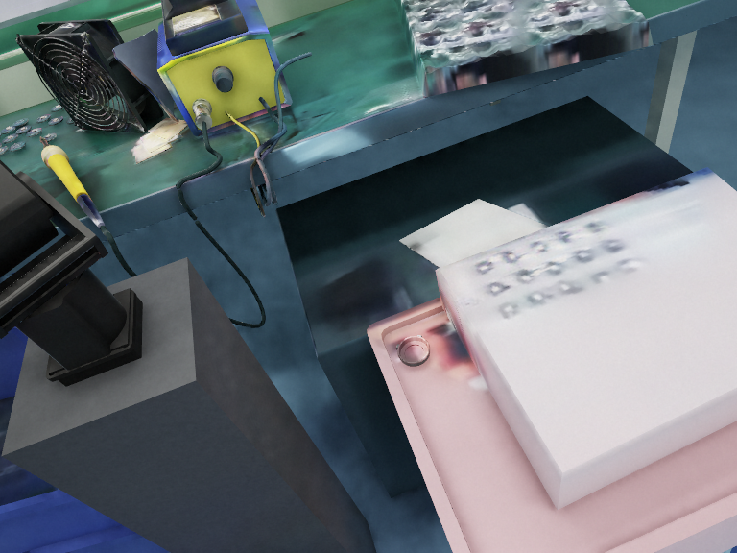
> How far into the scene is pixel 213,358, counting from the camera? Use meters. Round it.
around 0.44 m
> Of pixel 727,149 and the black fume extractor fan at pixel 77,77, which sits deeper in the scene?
pixel 727,149
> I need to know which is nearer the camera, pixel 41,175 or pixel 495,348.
pixel 495,348
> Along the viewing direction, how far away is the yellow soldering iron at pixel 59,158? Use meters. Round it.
around 0.61 m
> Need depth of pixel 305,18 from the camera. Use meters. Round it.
around 0.81 m
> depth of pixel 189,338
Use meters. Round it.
around 0.41 m
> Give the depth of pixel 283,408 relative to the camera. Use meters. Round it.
around 0.63 m
